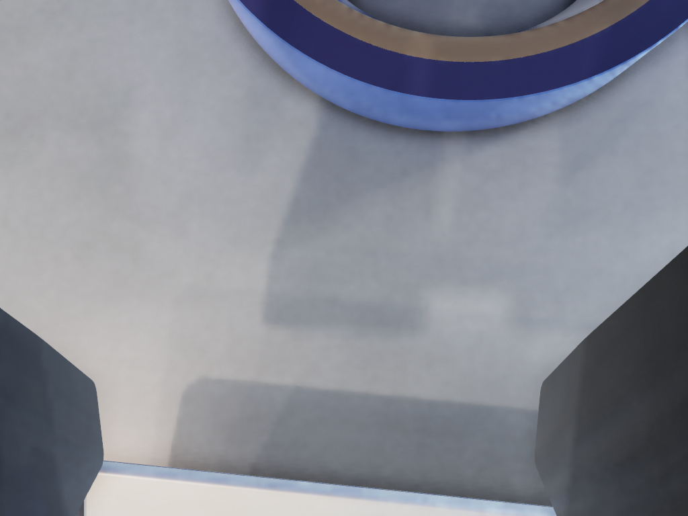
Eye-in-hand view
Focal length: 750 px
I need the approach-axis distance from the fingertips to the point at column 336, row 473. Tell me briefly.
Something like 1.4 inches.
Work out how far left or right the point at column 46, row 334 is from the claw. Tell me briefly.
Approximately 2.1 inches to the left.
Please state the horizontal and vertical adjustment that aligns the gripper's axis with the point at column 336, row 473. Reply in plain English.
0.1 inches to the right and 1.3 inches down in the tool frame.
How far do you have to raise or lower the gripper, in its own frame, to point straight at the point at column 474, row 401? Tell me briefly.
It's 0.8 inches down in the gripper's frame.
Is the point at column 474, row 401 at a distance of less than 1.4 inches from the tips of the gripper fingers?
no
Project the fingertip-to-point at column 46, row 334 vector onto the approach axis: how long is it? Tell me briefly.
That'd be 1.8 inches.
